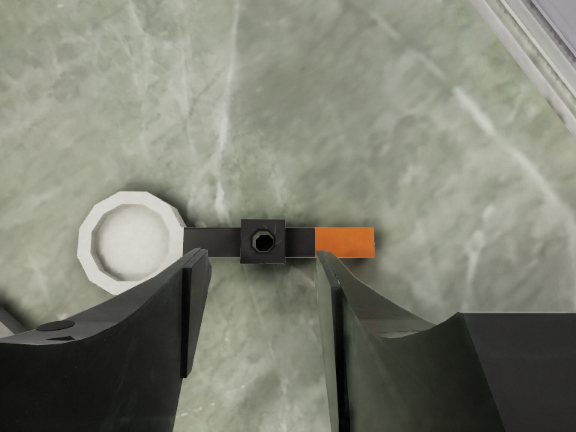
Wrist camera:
Operator: So how far away from us is point (395, 76) in this picture, in meters? Reply in plain English.
Robot: Roughly 0.196 m.
Operator: In terms of depth, which comes first from the camera: point (49, 299) or point (331, 425)? Reply in plain English.
Robot: It's point (331, 425).
Operator: In this photo, does point (276, 190) lie less than 0.1 m from the point the shot was taken from? Write 1 for yes and 0 for no.
Robot: 0
